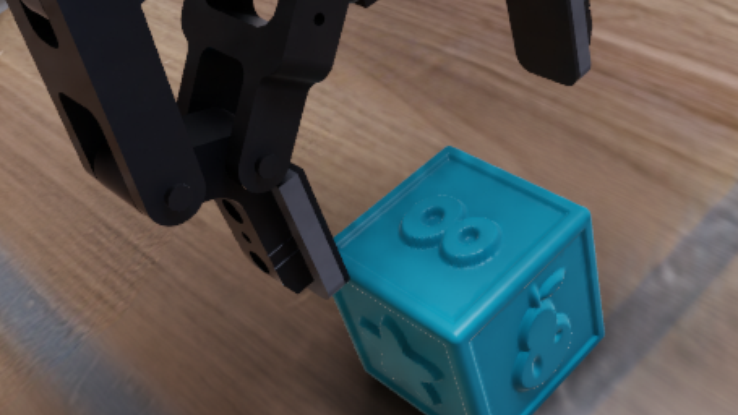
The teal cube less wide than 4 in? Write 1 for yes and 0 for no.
1
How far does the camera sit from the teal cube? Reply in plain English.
9.0 in, roughly.
